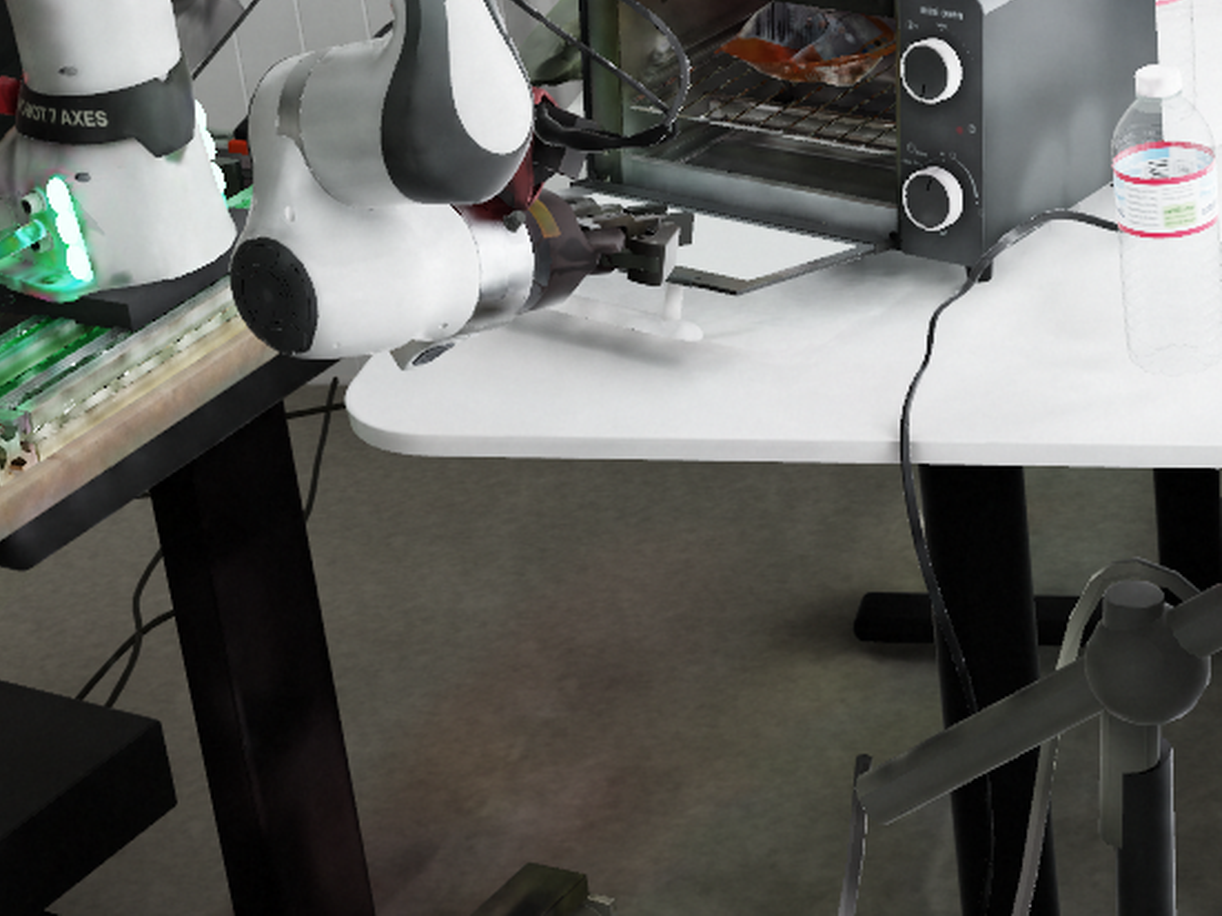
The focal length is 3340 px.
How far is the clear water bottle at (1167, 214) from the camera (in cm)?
215.5
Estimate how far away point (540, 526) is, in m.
3.688
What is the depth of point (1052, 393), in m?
2.103
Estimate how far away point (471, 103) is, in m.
1.834
